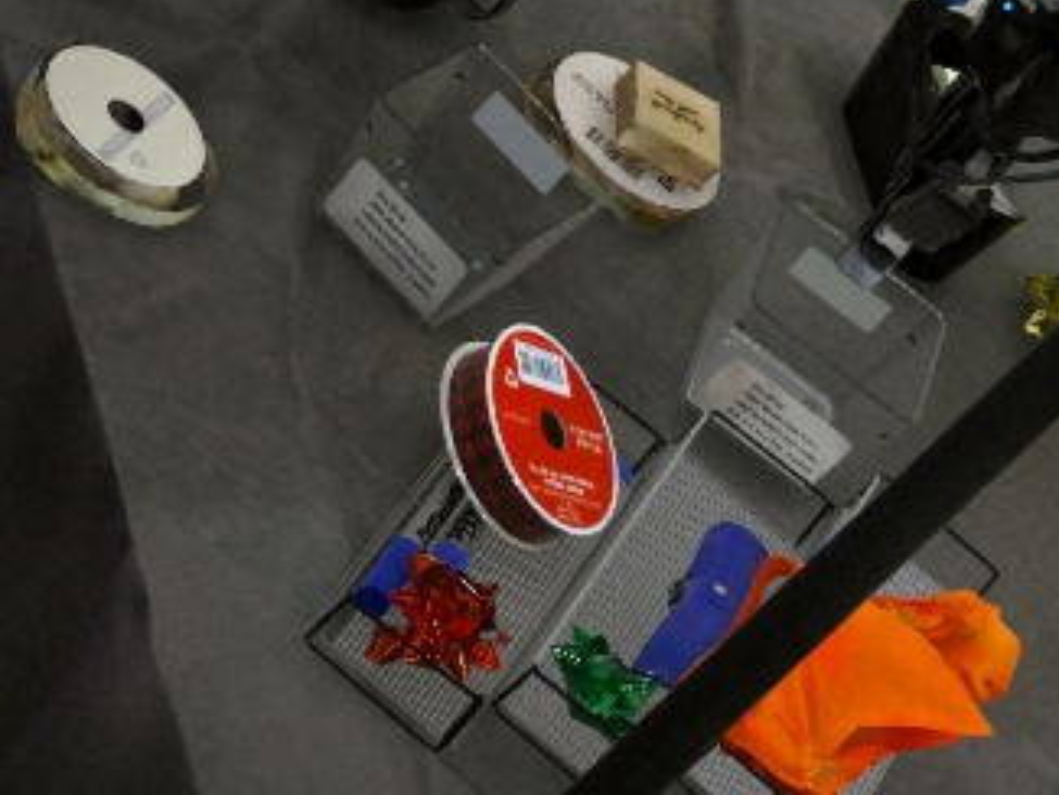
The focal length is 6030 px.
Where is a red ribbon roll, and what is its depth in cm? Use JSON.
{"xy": [526, 379], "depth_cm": 268.5}
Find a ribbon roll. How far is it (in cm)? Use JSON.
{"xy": [73, 138], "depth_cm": 266.8}
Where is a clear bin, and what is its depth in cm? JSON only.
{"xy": [803, 382], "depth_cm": 282.1}
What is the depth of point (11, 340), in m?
2.647
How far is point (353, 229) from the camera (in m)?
2.769
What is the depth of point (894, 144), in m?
3.099
